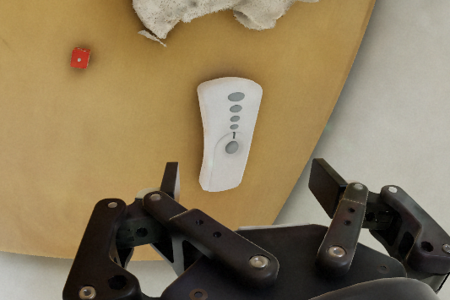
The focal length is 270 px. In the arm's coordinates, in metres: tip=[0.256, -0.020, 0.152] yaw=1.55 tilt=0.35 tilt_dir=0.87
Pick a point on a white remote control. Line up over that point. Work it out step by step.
White remote control: pixel (230, 144)
Spot straight below the gripper: (196, 100)
Gap right in the image ≈ 0.025 m
Gap up in the image ≈ -0.033 m
Image right, in the arm's axes = (cos(yaw), sin(yaw)) = (cos(1.55), sin(1.55)) = (0.021, 1.000)
Image up, in the arm's axes = (-sin(yaw), cos(yaw)) = (-1.000, 0.021)
Move = gap right × image right + gap up × image up = 0.025 × (0.021, 1.000) + (-0.033) × (-1.000, 0.021) = (0.034, 0.024) m
New position = tip + move = (0.256, -0.020) + (0.034, 0.024) = (0.290, 0.004) m
Length of the move = √(0.034² + 0.024²) = 0.042 m
Already lined up (within 0.02 m)? 0.042 ≥ 0.02, so no
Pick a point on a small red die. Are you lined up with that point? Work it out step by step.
Small red die: pixel (78, 57)
Spot straight below the gripper: (196, 100)
Gap right in the image ≈ -0.103 m
Gap up in the image ≈ 0.060 m
Image right, in the arm's axes = (cos(yaw), sin(yaw)) = (cos(1.55), sin(1.55)) = (0.021, 1.000)
Image up, in the arm's axes = (-sin(yaw), cos(yaw)) = (-1.000, 0.021)
Move = gap right × image right + gap up × image up = -0.103 × (0.021, 1.000) + 0.060 × (-1.000, 0.021) = (-0.062, -0.102) m
New position = tip + move = (0.256, -0.020) + (-0.062, -0.102) = (0.194, -0.122) m
Length of the move = √((-0.062)² + (-0.102)²) = 0.119 m
Lined up (within 0.02 m)? 0.119 ≥ 0.02, so no
